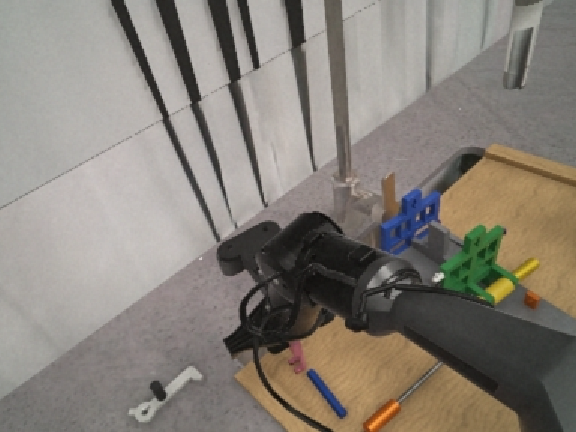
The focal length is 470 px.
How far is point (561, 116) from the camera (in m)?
0.928
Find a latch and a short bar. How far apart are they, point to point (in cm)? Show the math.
Latch: at (191, 374), depth ≈ 63.9 cm
Short bar: at (317, 377), depth ≈ 60.4 cm
Offset across the image ≈ 16.8 cm
Depth offset = 63.9 − 60.4 = 3.5 cm
Straight-line distance = √(offset across the image² + depth offset²) = √(16.8² + 3.5²) = 17.2 cm
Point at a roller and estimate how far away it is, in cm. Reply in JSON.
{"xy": [503, 290], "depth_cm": 61.8}
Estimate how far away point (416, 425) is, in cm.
54.7
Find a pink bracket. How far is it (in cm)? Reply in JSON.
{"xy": [299, 356], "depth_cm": 61.7}
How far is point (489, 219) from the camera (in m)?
0.767
